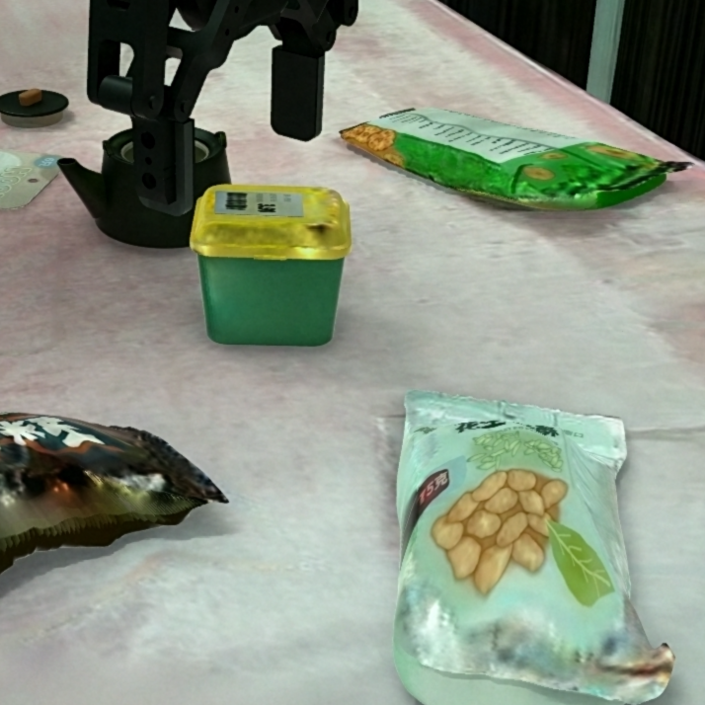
How far away does the black round lid at (39, 108) sit from the point where this was shot?
1: 0.633 metres
2: 1.694 metres
3: 1.035 metres
4: 0.387 metres
3
Where along the depth axis is the dark snack bag at (30, 504), counting from the camera?
1: 0.836 metres
2: 0.563 metres
2
For this image, determine the depth of the green snack pack at (504, 160).
1: 0.482 metres
2: 1.835 metres
3: 0.940 metres
3
Point (139, 173): less than 1 metre from camera?
1: No
2: Yes
2
What's the camera depth reading for the yellow-lidded box at (281, 239)?
1: 0.377 metres
2: 0.715 metres
2
Camera-to-point (443, 690) range?
1: 0.502 metres
2: 0.945 metres
3: 0.267 metres
4: 0.142 metres
1
Looking at this photo, what's the depth of point (53, 490)?
1: 0.371 metres
2: 0.572 metres
3: 0.241 metres
4: 0.881 metres
2
What's the depth of point (419, 556) in this frame?
1: 2.227 metres
2: 0.545 metres
3: 1.102 metres
4: 4.502 metres
2
